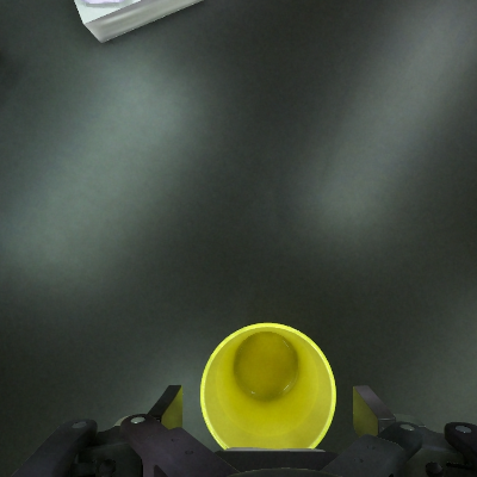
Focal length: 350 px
wrist-cam end effector alignment to the yellow cup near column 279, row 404: right: 11 mm, down: 35 mm
depth at the yellow cup: 261 mm
pixel column 472, row 14 side relative to gripper (left/right): right
pre-approach fingertip alignment for pixel column 371, row 117: right: 96 mm, up: 200 mm
pixel column 14, row 305 alignment move from the gripper's centerline: left: 206 mm, up: 34 mm
